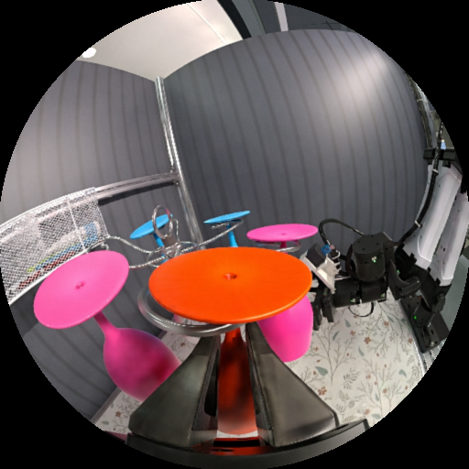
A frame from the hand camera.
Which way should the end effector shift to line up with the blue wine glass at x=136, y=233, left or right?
Left!
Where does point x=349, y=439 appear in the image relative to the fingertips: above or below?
Point x=349, y=439 appears below the fingertips in the image.
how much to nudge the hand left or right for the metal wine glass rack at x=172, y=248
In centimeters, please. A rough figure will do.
6cm to the left.
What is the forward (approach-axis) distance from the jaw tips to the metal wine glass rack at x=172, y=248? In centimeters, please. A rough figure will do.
7cm.
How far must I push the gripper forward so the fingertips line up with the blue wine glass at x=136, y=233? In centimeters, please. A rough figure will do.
Close to 14cm.
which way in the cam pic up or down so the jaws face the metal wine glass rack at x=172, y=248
Looks like up.
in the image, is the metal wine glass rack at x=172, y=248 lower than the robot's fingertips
No.
